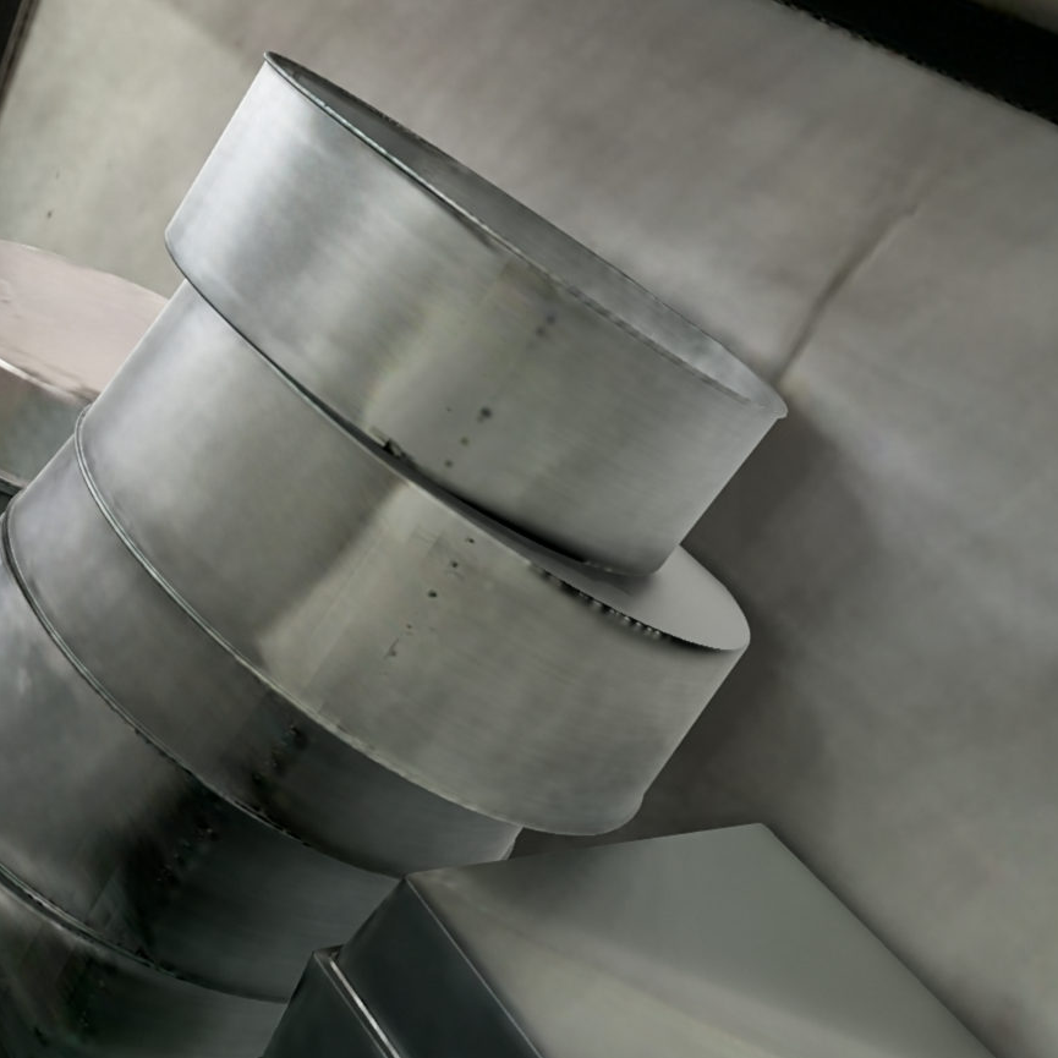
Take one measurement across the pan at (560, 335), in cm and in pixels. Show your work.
True size ≈ 22.6 cm
Edge pixels: (206, 160), (711, 502)
Size in the image = √((711 − 206)² + (502 − 160)²) = 610 px
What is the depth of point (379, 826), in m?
0.531
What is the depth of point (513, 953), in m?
0.447
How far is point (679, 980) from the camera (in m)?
0.481
